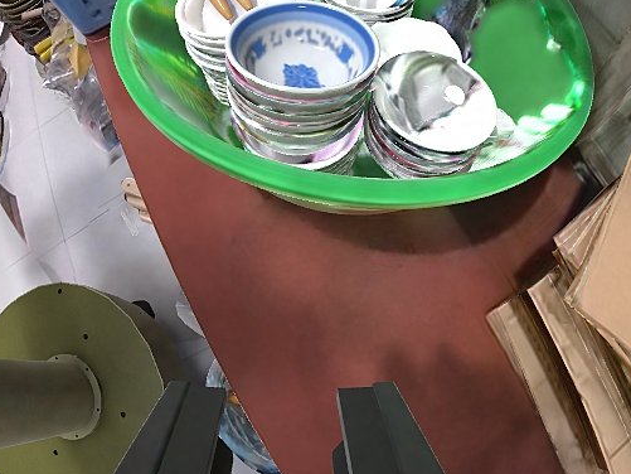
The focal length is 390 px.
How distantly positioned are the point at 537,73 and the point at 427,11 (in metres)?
0.15

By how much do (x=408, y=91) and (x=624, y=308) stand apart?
21.4 cm

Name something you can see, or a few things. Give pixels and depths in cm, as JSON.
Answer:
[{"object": "white bowls", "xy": [403, 107], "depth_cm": 28.1}, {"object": "small white bowl", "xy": [193, 8], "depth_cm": 25.6}]

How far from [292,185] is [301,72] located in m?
0.10

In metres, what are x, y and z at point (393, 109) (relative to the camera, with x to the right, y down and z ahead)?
(0.059, -0.095, 0.277)

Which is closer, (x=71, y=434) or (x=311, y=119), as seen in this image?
(x=311, y=119)

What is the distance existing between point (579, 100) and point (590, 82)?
0.02m

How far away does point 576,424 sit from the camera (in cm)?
26.3

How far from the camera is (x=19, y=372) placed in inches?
19.22

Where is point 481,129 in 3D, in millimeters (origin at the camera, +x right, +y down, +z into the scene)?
(116, -75, 249)

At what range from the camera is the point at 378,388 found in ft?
0.24

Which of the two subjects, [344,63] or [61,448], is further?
[61,448]

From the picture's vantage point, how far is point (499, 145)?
27.7cm

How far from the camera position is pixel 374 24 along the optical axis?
0.32 m

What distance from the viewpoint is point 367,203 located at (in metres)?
0.18

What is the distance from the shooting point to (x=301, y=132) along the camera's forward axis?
211mm

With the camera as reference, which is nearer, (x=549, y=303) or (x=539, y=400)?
(x=549, y=303)

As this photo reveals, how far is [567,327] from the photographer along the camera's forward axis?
19.4 centimetres
